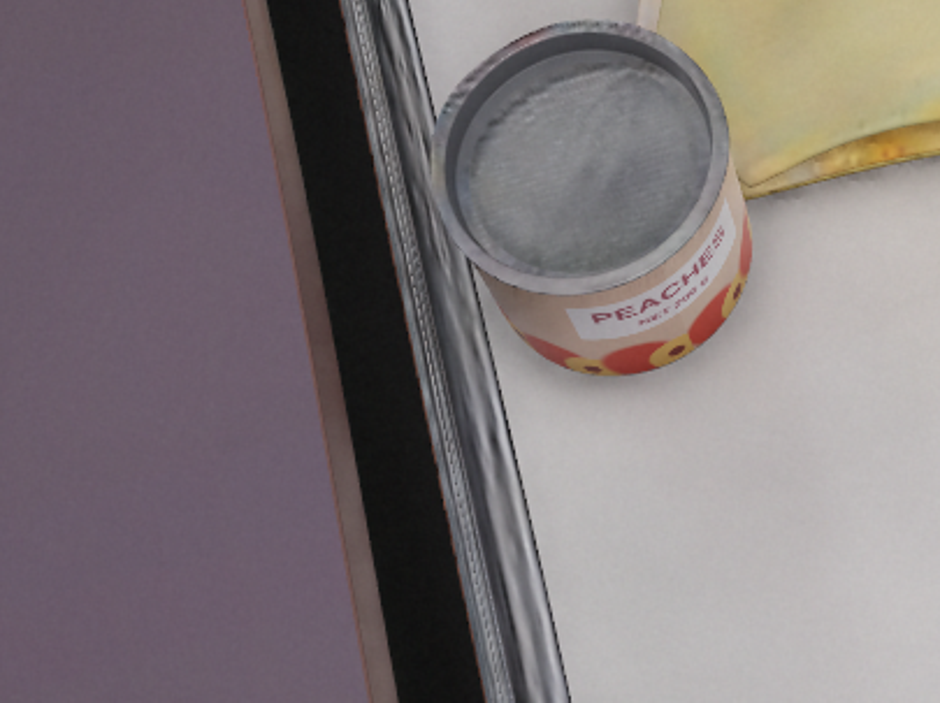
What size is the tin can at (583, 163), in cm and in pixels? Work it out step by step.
Actual size ≈ 8.2 cm
Edge pixels: (505, 46), (703, 343)
Size in pixels = √((703 - 505)² + (343 - 46)²) = 357 px
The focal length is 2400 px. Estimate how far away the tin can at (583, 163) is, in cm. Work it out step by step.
Distance = focal length × actual size / size in pixels = 2400 × 8.2 / 357 = 55.1 cm
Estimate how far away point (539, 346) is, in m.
0.56
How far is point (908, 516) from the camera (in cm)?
53.6
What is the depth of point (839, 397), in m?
0.55
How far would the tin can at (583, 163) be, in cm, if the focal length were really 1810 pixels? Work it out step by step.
Distance = focal length × actual size / size in pixels = 1810 × 8.2 / 357 = 41.6 cm
